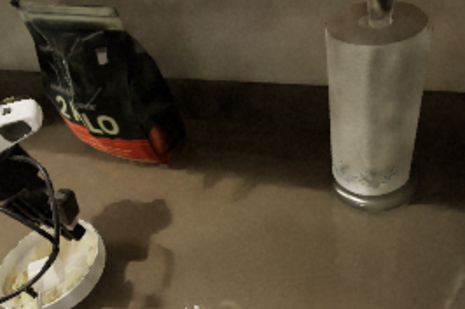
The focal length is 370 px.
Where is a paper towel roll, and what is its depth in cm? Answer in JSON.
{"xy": [390, 42], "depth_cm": 43.0}
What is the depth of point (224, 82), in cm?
80.7
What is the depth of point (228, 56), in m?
0.766
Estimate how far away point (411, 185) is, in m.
0.639
